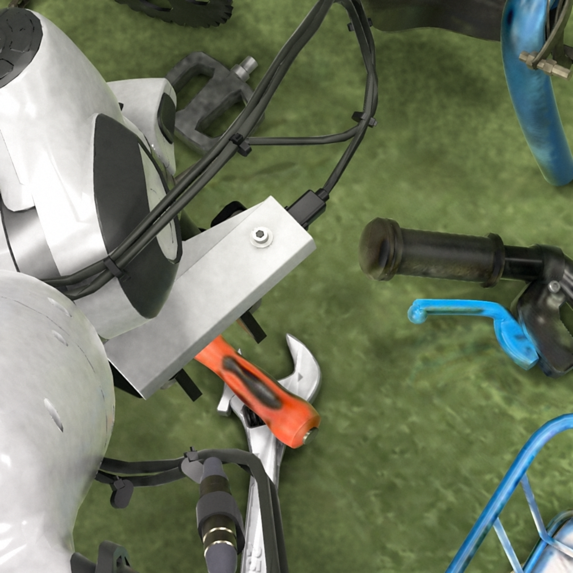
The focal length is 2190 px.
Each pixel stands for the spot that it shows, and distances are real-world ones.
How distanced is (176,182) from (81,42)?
0.388 metres

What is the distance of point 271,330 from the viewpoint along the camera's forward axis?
153.6 cm

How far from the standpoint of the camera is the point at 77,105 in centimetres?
113.7

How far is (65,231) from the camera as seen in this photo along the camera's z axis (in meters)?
1.100

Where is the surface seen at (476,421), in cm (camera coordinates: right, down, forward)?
(13.0, 9.2, 149.7)

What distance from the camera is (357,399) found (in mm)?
1512

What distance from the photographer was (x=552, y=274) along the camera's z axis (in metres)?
1.480

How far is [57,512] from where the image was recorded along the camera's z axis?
0.819 m

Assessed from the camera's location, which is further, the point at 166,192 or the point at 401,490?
the point at 401,490

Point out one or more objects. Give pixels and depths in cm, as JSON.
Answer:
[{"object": "black handlebar", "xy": [528, 322], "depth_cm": 147.0}, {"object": "orange screwdriver", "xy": [302, 425], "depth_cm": 146.2}, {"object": "pedal", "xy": [216, 95], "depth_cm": 157.9}, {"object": "blue wire basket", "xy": [507, 484], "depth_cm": 131.3}]

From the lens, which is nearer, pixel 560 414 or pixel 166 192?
pixel 166 192

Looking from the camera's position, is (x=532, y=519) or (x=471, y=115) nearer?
(x=532, y=519)

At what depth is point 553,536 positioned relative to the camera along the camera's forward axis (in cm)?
146.5

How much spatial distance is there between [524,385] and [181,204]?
48.0cm

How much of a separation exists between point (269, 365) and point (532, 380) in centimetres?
18.2

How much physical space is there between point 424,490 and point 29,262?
468 mm

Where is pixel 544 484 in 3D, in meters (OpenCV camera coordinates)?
(0.174, 0.133, 1.478)

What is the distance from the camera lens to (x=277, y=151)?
1580 mm
